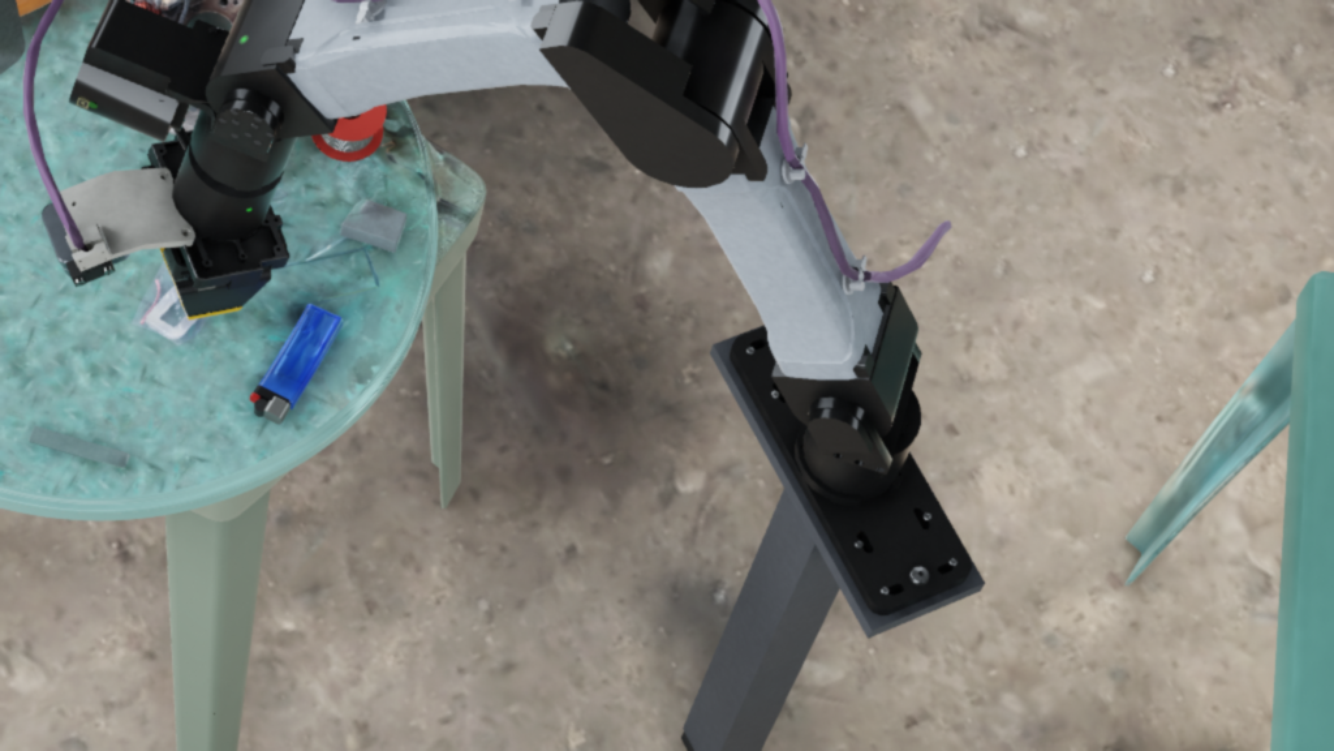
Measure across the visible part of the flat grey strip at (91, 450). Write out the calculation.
True span ~ 5.9 cm
Edges: (31, 433), (127, 461)
Span in the image = sqrt((127 - 31)**2 + (461 - 433)**2) = 100 px
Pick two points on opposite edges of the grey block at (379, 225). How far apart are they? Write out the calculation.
True span ~ 3.6 cm
Edges: (348, 215), (402, 233)
Span in the image = sqrt((402 - 348)**2 + (233 - 215)**2) = 57 px
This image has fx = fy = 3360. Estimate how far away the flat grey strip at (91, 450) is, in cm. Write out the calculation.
Depth = focal length * true span / span in the image = 3360 * 5.9 / 100 = 198.2 cm
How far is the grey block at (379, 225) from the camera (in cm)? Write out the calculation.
Depth = focal length * true span / span in the image = 3360 * 3.6 / 57 = 212.2 cm
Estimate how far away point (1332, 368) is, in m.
2.22
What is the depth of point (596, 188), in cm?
269.1
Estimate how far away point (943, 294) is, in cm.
269.6
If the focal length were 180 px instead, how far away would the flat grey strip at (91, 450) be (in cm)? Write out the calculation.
Depth = focal length * true span / span in the image = 180 * 5.9 / 100 = 10.6 cm
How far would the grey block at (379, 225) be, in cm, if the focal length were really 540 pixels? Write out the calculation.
Depth = focal length * true span / span in the image = 540 * 3.6 / 57 = 34.1 cm
